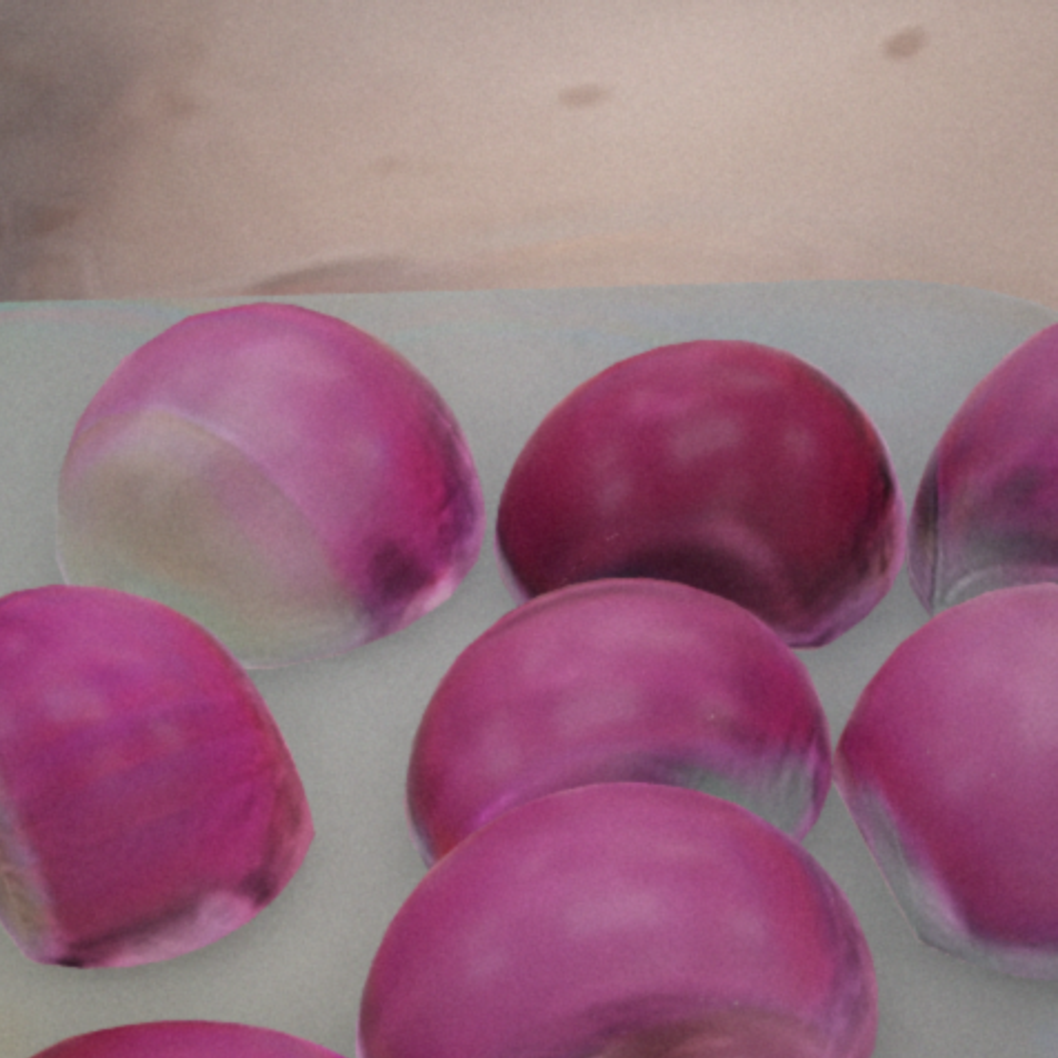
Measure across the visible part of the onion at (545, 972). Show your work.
Actual size: about 5.0 cm
Opposite edges: (362, 994), (864, 934)
Size in the image = sqrt((864 - 362)^2 + (994 - 934)^2) = 506 px
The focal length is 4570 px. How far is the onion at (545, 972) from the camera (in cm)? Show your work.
Depth = focal length * actual size / size in the image = 4570 * 5.0 / 506 = 45.2 cm
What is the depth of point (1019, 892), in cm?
45.9
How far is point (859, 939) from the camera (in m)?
0.454
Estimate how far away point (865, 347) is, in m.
0.537
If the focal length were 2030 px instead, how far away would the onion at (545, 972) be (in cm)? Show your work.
Depth = focal length * actual size / size in the image = 2030 * 5.0 / 506 = 20.1 cm
